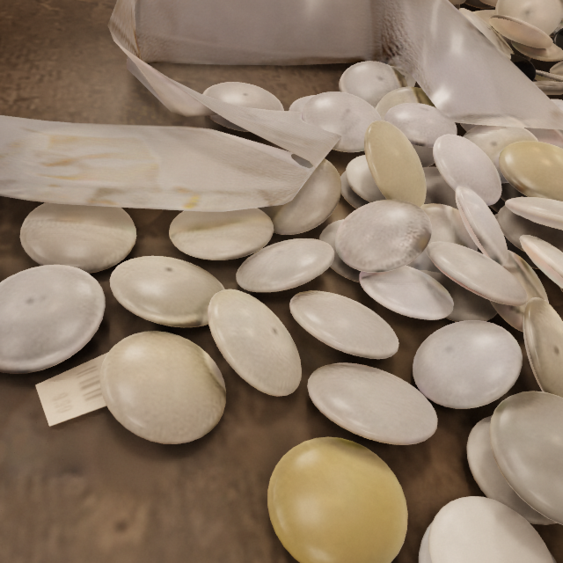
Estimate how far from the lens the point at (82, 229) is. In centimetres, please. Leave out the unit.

22.3

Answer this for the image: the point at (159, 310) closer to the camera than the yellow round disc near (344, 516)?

No

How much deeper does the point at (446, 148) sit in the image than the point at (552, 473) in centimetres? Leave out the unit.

9.7

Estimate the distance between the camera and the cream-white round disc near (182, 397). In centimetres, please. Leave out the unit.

18.1

